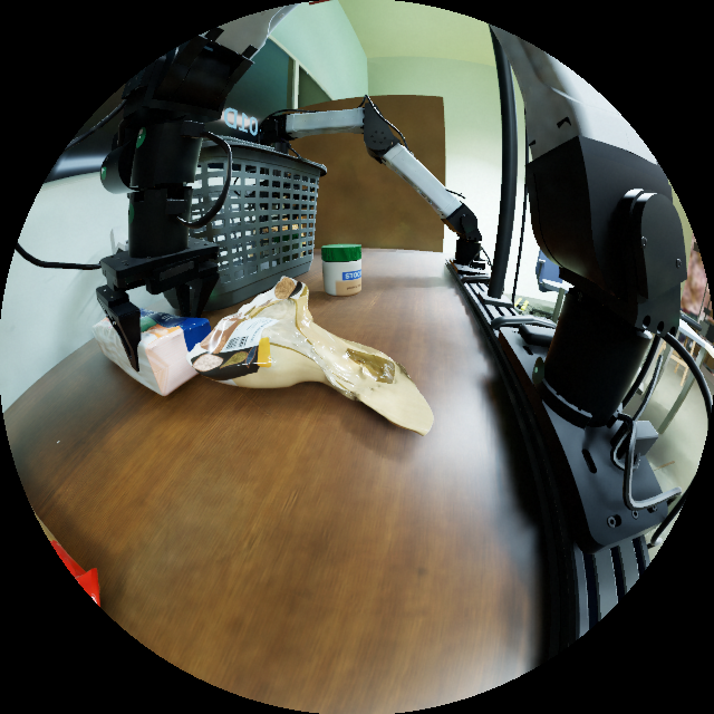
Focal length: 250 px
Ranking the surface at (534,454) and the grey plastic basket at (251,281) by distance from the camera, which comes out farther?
The grey plastic basket at (251,281)
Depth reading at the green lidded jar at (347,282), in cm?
38.8 cm
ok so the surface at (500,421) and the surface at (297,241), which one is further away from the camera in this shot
The surface at (297,241)
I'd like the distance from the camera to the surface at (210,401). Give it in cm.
18.0 cm
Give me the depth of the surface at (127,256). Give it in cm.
12.9 cm
